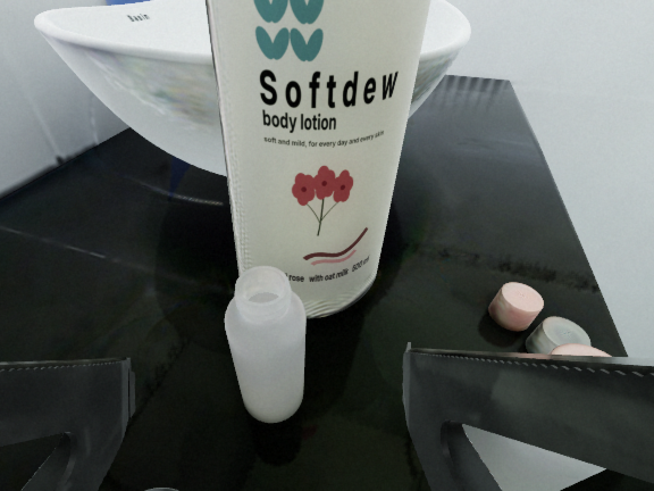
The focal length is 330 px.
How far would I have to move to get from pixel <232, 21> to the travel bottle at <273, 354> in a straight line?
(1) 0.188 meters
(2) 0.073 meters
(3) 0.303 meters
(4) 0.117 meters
4
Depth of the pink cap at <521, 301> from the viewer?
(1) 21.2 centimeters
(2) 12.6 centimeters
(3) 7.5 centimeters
1
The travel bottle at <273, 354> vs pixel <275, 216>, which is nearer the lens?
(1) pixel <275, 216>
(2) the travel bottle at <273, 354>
2
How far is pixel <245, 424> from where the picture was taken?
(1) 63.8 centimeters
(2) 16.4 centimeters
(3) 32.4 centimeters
2
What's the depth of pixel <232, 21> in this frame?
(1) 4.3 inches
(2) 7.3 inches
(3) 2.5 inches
1
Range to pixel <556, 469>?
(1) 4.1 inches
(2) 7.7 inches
1
